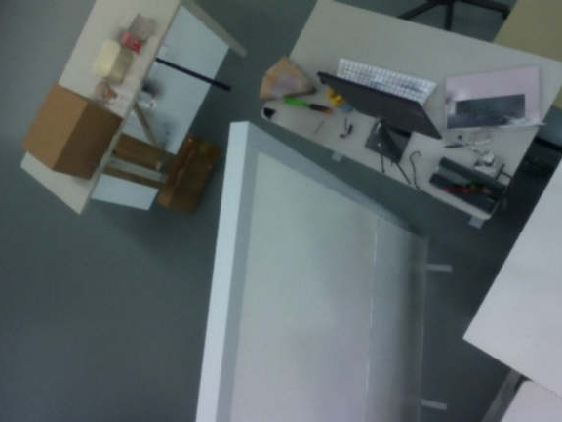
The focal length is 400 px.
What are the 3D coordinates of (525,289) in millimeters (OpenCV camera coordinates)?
(779, 251, 1225)

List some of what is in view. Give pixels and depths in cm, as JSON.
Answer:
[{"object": "tan wedge", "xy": [290, 82], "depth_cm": 177.5}, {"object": "monitor", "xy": [383, 141], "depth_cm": 130.8}, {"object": "scissors", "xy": [450, 147], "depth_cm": 143.7}, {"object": "laptop", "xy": [468, 108], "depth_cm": 141.1}, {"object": "dark rectangular box", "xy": [451, 180], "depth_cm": 137.8}, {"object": "stop button", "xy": [484, 166], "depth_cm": 133.0}]

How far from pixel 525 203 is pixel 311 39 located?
130.7 cm

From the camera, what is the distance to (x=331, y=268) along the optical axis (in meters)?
0.86

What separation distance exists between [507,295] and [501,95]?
2.277 feet

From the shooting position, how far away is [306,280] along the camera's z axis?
75.7 centimetres

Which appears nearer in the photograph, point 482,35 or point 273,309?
point 273,309

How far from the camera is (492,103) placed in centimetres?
137.5

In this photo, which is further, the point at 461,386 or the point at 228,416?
the point at 461,386

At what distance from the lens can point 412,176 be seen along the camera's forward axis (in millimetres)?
1492

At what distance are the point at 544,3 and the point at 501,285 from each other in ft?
3.37

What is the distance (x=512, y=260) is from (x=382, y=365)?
54.3 centimetres

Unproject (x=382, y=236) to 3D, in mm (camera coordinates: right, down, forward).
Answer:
(321, 81, 1243)

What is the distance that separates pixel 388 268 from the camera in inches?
51.90

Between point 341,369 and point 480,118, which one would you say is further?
point 480,118

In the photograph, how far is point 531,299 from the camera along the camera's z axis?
121.3 centimetres

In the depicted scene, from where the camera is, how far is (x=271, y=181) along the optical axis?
2.086 feet

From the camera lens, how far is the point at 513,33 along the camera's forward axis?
4.651ft
